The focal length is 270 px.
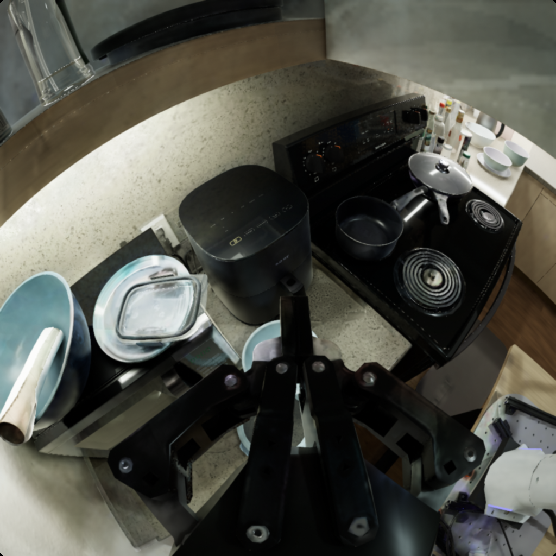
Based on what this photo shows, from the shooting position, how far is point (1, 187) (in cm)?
15.1

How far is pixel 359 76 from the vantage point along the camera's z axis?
2.290ft

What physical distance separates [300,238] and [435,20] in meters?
0.46

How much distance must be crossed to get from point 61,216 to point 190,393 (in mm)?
580

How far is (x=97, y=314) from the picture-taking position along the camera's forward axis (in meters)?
0.44

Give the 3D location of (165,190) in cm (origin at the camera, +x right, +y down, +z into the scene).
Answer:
(-26.9, -20.9, 58.6)

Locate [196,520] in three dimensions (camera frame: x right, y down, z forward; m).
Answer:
(-0.024, 0.072, 0.054)

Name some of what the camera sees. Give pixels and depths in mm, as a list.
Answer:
- pan lid (445, 178): 790 mm
- black lid (174, 33): 187 mm
- black pot (372, 238): 766 mm
- small pale green bowl (493, 161): 978 mm
- black air fryer (256, 238): 508 mm

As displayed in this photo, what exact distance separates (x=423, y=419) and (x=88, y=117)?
326mm

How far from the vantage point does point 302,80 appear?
1.958 feet

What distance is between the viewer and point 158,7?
28.9 cm

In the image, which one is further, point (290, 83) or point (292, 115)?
point (292, 115)

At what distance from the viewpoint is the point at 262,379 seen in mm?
95

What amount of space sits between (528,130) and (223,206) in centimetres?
54.4

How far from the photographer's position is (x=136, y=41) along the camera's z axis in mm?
188

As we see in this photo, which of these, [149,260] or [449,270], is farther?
[449,270]

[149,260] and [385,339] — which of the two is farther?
[385,339]

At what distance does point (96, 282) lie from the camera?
0.50 metres
